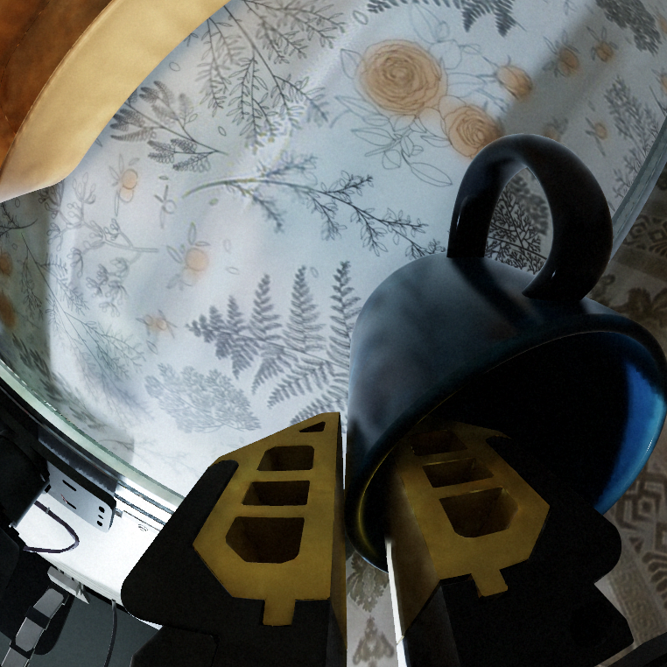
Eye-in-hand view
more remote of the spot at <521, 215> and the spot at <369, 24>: The spot at <521, 215>.
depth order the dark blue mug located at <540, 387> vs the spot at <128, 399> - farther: The spot at <128, 399>.
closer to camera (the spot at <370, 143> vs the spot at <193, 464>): The spot at <370, 143>.
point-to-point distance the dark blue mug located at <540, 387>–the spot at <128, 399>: 0.234 m.
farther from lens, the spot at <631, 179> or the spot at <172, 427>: The spot at <172, 427>.
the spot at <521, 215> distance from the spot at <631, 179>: 0.088 m.
